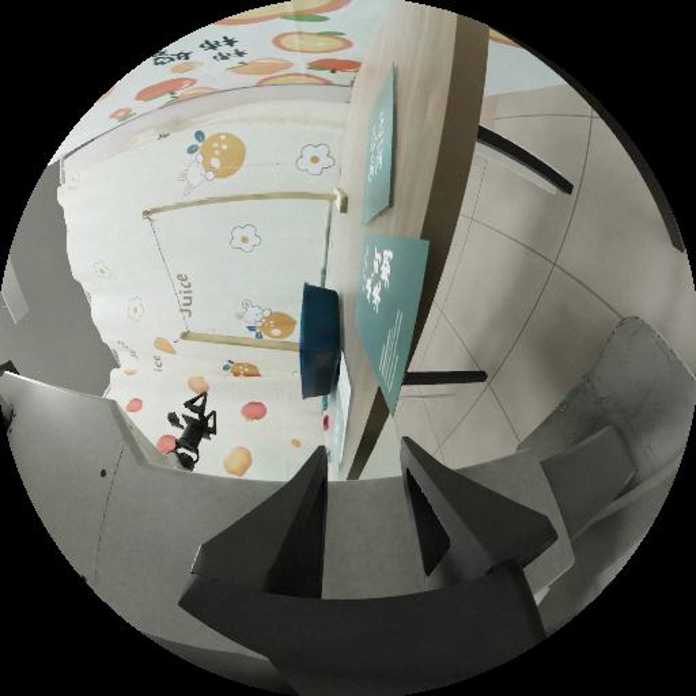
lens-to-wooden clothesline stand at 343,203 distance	0.348 m.
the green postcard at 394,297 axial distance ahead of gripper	0.051 m.
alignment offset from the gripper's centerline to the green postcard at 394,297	Right by 0.019 m; up by 0.063 m.
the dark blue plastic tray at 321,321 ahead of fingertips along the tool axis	0.279 m.
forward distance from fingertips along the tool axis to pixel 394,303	0.050 m.
